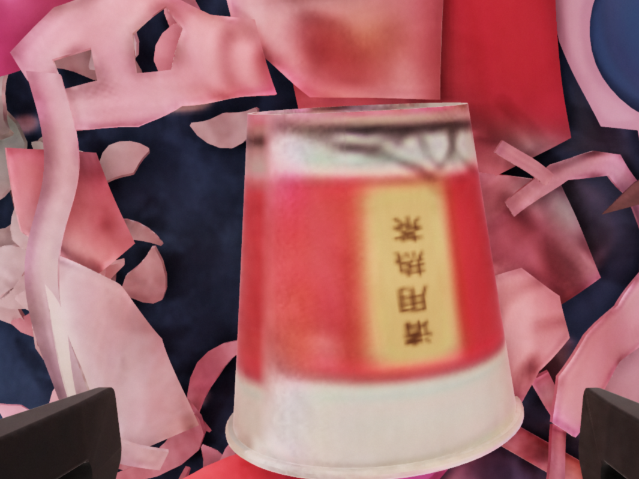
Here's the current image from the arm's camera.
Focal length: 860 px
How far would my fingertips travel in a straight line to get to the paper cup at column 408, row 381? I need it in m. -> approximately 0.042 m
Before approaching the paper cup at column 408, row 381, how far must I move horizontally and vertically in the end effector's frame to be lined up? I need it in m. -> right: 0.012 m, down: 0.014 m
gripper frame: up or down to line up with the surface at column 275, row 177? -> up
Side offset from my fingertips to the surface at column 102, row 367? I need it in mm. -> left: 70 mm
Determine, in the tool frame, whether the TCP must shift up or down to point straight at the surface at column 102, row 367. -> down
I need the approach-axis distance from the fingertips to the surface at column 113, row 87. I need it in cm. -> approximately 7.8 cm
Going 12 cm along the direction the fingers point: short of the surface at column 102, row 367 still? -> no
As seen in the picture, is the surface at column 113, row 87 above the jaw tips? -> yes
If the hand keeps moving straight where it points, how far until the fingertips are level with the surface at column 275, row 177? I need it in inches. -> approximately 2.2 in
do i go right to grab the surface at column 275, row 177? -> no
